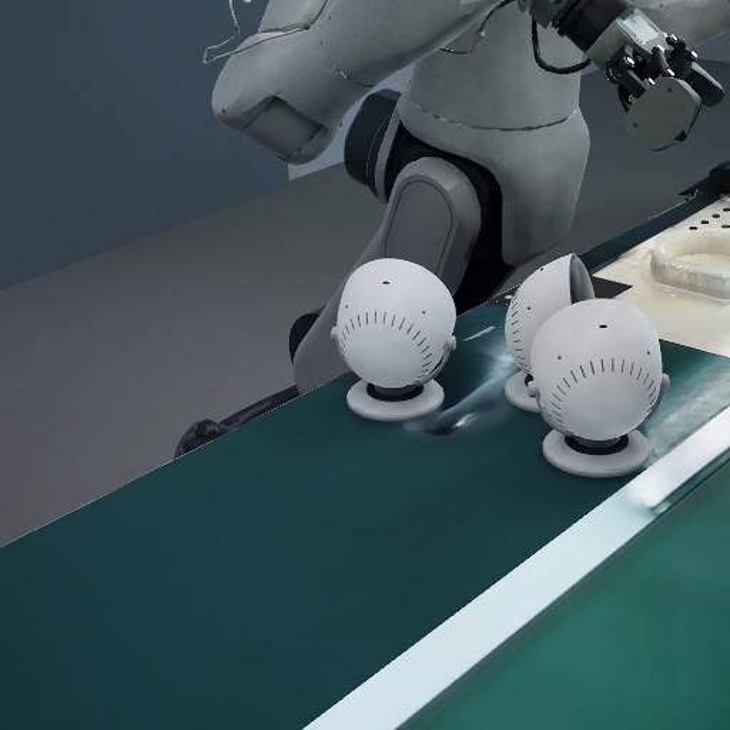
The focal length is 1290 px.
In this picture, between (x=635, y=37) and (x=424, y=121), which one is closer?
(x=635, y=37)

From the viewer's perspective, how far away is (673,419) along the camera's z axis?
1.226 m

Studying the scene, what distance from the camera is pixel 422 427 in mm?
1238

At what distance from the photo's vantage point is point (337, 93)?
122.1cm

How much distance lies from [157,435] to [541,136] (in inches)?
58.92

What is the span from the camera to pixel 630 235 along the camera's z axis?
1.681 meters

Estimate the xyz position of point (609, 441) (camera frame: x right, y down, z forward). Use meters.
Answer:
(0.218, 0.068, 1.152)

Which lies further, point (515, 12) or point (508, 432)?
point (515, 12)

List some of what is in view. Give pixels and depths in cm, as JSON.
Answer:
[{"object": "white translucent fixture", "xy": [663, 271], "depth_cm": 152.0}, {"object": "white rounded appliance", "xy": [600, 344], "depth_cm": 110.3}]

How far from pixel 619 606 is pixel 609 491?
16.5 cm

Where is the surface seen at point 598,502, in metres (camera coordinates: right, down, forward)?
(0.198, 0.117, 1.100)

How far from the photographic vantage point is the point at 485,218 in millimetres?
1669

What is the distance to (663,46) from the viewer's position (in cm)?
108.7

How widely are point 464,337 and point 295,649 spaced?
55.8cm

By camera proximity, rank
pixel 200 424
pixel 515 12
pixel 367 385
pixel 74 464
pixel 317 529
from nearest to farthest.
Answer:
pixel 317 529 < pixel 367 385 < pixel 515 12 < pixel 200 424 < pixel 74 464

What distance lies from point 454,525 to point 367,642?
0.552 ft

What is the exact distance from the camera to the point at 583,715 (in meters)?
0.864

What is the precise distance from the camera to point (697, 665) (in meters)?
0.904
